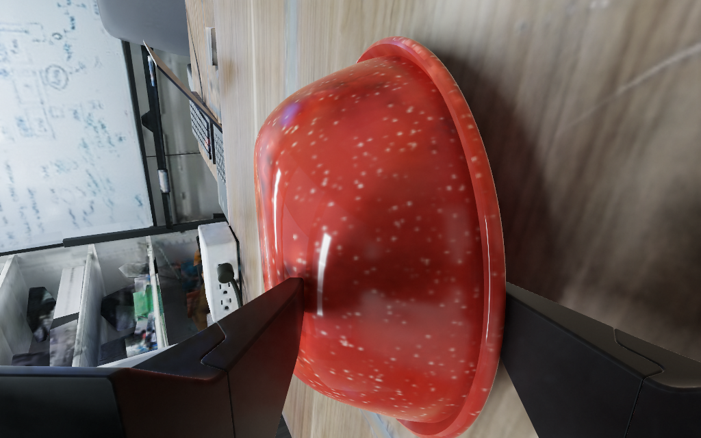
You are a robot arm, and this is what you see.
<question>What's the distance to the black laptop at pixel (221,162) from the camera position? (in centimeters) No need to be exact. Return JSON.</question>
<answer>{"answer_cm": 84}</answer>
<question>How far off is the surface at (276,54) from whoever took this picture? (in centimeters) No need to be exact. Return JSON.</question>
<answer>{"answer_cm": 30}</answer>
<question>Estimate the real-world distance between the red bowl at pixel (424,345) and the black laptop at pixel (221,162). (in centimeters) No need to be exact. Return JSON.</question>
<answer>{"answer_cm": 82}</answer>
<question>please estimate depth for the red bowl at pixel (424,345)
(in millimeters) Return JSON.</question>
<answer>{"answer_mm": 102}</answer>
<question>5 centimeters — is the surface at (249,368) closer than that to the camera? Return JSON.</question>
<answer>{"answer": false}</answer>
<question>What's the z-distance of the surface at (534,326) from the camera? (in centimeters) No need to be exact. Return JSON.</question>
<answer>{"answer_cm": 8}</answer>
